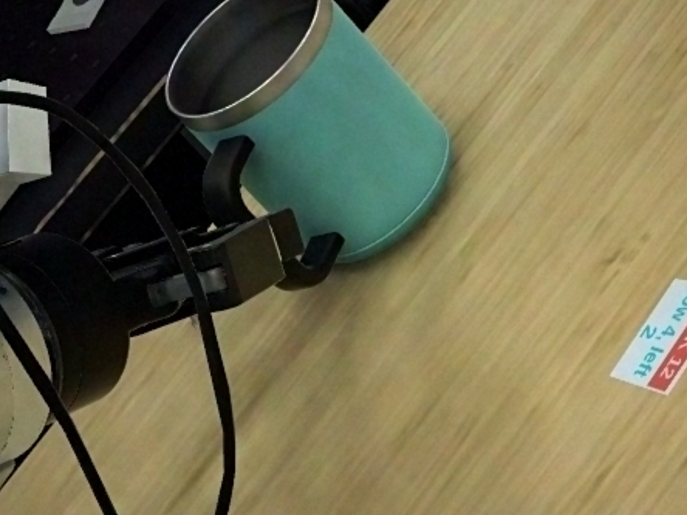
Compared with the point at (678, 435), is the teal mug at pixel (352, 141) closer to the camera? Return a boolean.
False
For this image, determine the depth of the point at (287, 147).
117.9 centimetres.
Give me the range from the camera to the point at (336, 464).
114.4 centimetres.
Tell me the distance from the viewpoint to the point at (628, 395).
105.5 centimetres.
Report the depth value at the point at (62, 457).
128.3 centimetres.
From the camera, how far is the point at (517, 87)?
124.8 centimetres.
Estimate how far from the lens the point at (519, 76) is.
125.4 centimetres.
